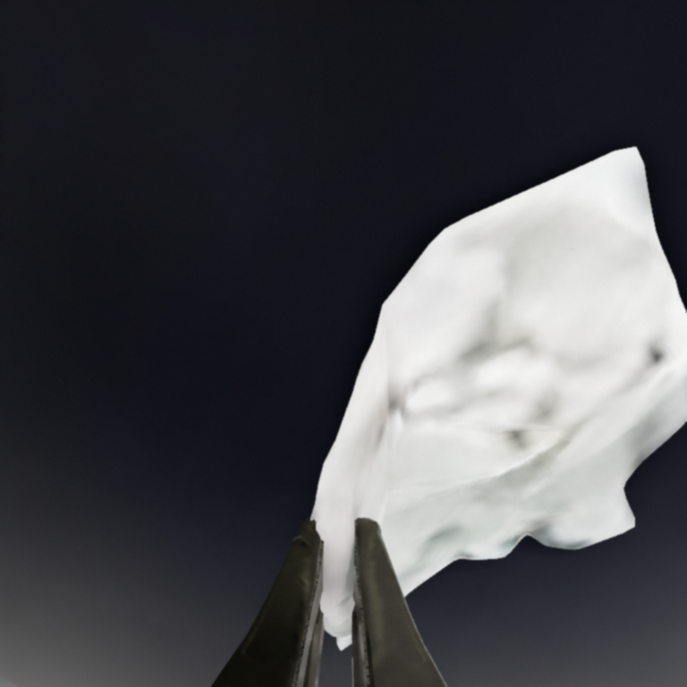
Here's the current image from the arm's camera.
Operator: Depth to the point at <649, 14>, please. Report lengths in cm.
Robot: roughly 7.3 centimetres
Operator: I need the actual distance from the point at <182, 258> to the point at <485, 406>, not the on-screen one. Report lengths in cm.
Robot: roughly 8.7 centimetres
Operator: Can you see whether the point at <574, 134> or the point at <485, 406> is farther from the camera?
Robot: the point at <485, 406>
Operator: Is the point at <182, 258> farther from the camera than the point at <588, 4>, or is it the other way around?
Robot: the point at <182, 258>
